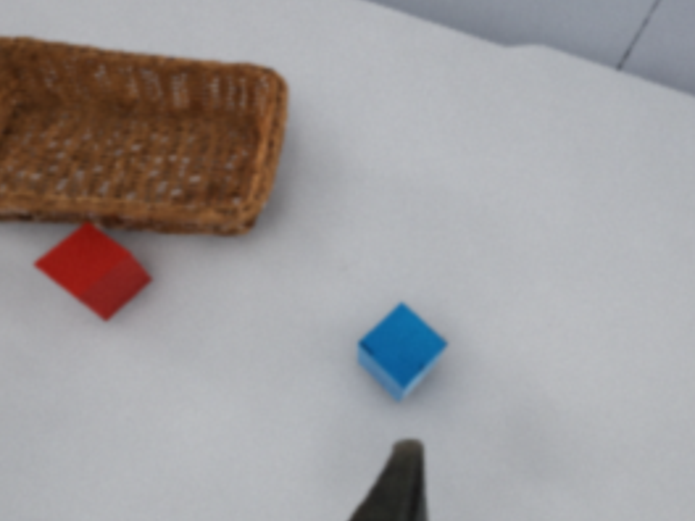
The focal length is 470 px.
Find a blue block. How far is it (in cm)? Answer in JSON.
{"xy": [406, 348], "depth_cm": 36.2}
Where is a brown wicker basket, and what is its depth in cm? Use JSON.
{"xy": [17, 93], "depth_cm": 46.4}
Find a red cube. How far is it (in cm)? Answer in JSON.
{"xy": [117, 280], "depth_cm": 37.7}
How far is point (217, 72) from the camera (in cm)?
46.5
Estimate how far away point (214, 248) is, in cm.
43.7
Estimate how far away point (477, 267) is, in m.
0.46
